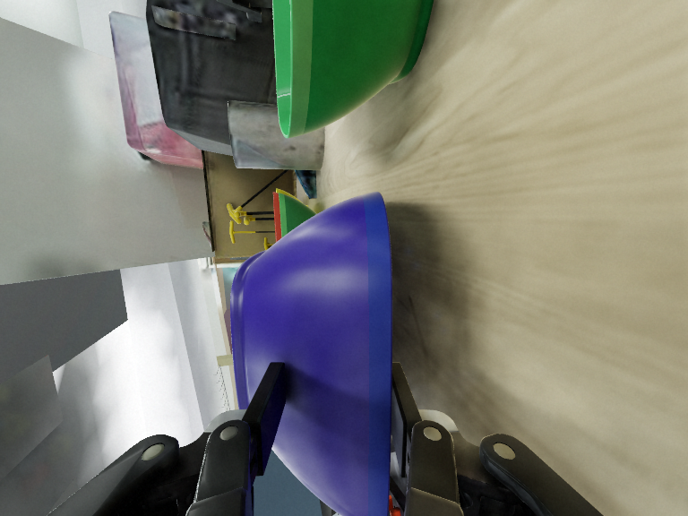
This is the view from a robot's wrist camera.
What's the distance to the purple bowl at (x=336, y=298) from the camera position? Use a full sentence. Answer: From the viewpoint of this photo, the purple bowl at (x=336, y=298) is 10.5 cm away.
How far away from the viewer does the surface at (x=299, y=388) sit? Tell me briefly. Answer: The surface at (x=299, y=388) sits 11.8 cm from the camera.
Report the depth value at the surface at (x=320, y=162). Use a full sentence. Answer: The photo places the surface at (x=320, y=162) at a depth of 46.4 cm.
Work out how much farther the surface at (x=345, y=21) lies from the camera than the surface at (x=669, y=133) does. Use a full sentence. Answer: The depth of the surface at (x=345, y=21) exceeds that of the surface at (x=669, y=133) by 4.9 cm.
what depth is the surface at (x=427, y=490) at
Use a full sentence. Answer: Seen from the camera, the surface at (x=427, y=490) lies at a depth of 6.0 cm.
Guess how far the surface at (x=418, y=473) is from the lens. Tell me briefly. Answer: The camera depth at the surface at (x=418, y=473) is 6.4 cm.
